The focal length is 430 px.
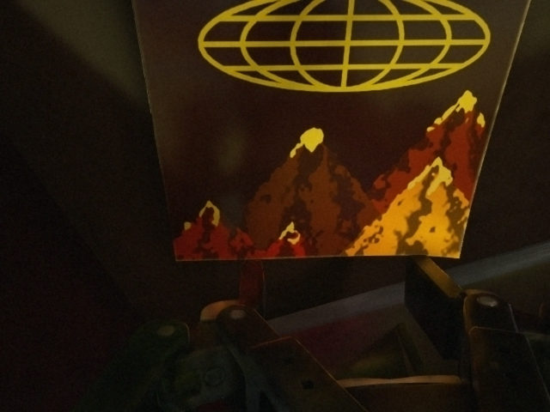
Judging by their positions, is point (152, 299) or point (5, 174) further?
point (152, 299)

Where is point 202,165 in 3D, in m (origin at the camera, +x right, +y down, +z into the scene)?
(-0.023, -0.013, 0.136)

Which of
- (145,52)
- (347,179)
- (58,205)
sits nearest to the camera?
(145,52)

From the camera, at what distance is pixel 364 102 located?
128 millimetres

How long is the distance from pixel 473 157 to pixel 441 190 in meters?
0.015

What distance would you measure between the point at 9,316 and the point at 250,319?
78mm

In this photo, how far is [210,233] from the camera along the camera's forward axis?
15.1cm

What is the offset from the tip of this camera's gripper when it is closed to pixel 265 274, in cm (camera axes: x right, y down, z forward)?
(-2.7, 0.4, 3.2)

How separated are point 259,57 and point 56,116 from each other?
8.3 centimetres

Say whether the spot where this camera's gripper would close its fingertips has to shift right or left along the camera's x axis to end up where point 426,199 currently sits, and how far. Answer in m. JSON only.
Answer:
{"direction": "right", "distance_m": 0.030}

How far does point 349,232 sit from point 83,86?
10.7 cm

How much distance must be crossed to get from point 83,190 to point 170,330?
87mm

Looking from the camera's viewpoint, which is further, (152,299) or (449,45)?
(152,299)

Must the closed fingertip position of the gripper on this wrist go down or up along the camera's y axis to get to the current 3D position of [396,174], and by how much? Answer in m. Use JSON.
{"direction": "up", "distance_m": 0.038}

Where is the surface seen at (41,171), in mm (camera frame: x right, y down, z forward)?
(-90, -13, 165)

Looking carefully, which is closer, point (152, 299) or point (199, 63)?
point (199, 63)

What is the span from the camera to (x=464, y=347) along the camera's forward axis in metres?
0.111

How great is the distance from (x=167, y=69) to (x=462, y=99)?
3.47 inches

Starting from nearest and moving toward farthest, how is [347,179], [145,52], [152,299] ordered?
[145,52] < [347,179] < [152,299]

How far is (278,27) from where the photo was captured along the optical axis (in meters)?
0.114

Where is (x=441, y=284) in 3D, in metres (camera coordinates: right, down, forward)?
(0.053, 0.025, 0.136)

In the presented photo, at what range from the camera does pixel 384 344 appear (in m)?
0.226

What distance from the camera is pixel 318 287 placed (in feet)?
0.681

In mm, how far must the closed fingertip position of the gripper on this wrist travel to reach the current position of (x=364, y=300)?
52

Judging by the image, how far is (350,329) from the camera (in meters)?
0.217

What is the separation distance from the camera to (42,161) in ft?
0.533

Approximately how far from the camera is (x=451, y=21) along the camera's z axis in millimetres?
117
